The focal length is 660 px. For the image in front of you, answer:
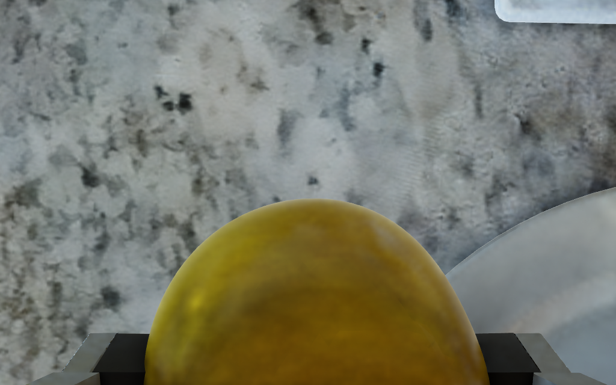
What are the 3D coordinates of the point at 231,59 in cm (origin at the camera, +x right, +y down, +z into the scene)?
(-3.0, -5.1, 25.3)

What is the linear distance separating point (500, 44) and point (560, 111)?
35 millimetres

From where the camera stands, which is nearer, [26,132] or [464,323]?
[464,323]

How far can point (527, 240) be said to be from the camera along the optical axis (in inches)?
9.17

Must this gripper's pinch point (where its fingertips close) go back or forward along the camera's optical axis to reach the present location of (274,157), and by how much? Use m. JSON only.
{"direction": "forward", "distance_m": 0.127}

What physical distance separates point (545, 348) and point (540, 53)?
169 mm

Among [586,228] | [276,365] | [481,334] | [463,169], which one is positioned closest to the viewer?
[276,365]

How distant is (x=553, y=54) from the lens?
0.832 feet

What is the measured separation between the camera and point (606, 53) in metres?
0.25

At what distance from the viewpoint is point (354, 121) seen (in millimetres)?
253

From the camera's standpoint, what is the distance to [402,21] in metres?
0.25

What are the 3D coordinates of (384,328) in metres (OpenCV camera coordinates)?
(0.011, 0.019, 0.092)

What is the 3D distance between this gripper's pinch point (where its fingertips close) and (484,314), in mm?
126

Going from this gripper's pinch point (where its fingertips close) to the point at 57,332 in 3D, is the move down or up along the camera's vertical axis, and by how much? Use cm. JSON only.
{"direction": "down", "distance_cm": 2.1}

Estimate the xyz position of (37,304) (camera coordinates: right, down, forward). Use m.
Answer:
(-0.104, 0.043, 0.253)

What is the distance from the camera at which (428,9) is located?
0.830 ft

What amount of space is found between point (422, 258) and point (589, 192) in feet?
0.57

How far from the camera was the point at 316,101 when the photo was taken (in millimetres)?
253

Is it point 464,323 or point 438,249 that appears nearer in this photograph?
point 464,323

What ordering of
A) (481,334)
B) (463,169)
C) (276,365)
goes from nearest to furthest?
(276,365)
(481,334)
(463,169)

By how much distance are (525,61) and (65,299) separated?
200mm

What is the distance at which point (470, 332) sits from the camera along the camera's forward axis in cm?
10.3

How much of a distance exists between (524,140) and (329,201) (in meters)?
0.17

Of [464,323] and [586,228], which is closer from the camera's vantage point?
[464,323]

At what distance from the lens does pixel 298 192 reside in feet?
0.83

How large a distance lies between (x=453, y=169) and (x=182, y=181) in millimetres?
105

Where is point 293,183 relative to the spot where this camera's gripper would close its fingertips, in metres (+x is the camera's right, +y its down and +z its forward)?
(-0.007, -0.037, 0.127)
